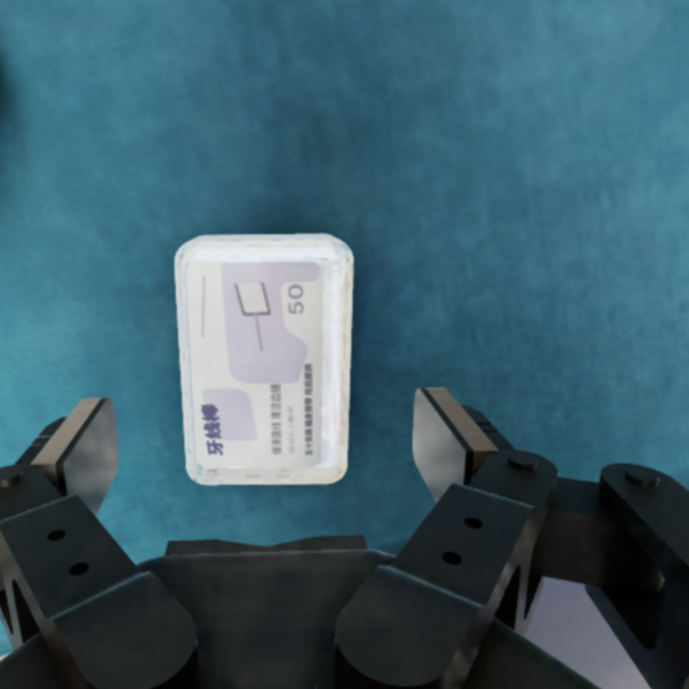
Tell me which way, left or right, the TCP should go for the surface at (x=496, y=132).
right

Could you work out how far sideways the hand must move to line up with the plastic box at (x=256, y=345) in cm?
left 0.3 centimetres

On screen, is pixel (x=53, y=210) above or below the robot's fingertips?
above

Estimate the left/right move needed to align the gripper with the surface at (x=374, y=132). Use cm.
right 4.0 centimetres

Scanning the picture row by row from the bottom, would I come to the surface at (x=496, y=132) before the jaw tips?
no

